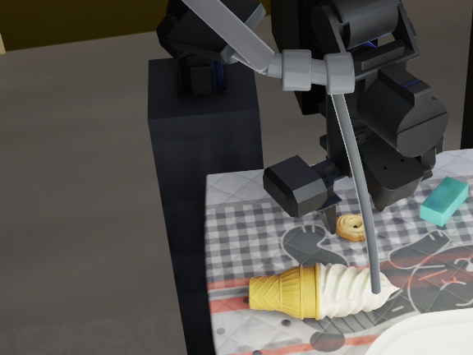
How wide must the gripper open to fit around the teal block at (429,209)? 0.033 meters
